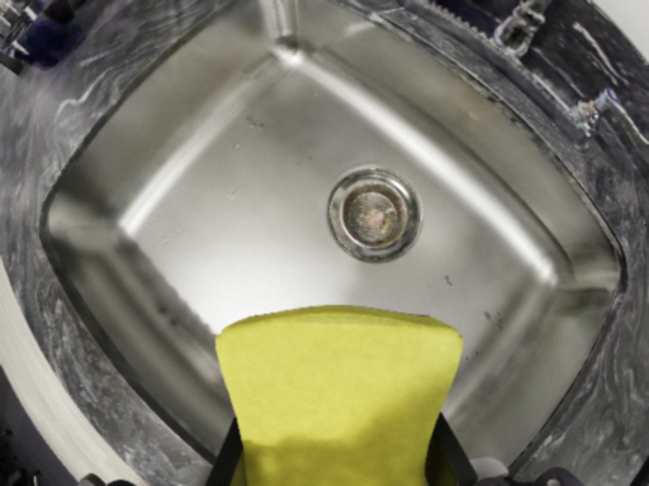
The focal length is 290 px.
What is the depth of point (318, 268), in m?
0.325
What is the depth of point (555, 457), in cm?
15.6
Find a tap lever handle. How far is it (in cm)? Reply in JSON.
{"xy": [605, 96], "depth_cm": 13.7}
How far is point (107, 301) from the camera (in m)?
0.227
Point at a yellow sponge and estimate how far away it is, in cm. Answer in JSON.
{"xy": [335, 401], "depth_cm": 7.4}
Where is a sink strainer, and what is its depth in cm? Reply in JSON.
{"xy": [383, 196], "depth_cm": 35.5}
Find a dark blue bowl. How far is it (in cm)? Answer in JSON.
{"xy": [66, 48], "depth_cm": 21.0}
